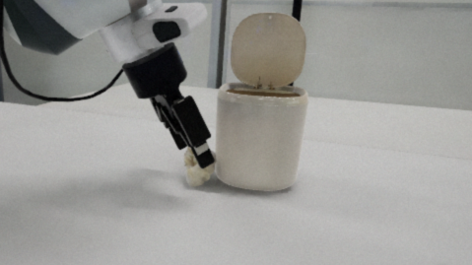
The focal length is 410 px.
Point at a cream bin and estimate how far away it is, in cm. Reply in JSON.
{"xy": [262, 99], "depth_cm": 54.9}
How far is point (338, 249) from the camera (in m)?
0.453
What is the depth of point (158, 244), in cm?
45.1
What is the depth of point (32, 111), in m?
1.045
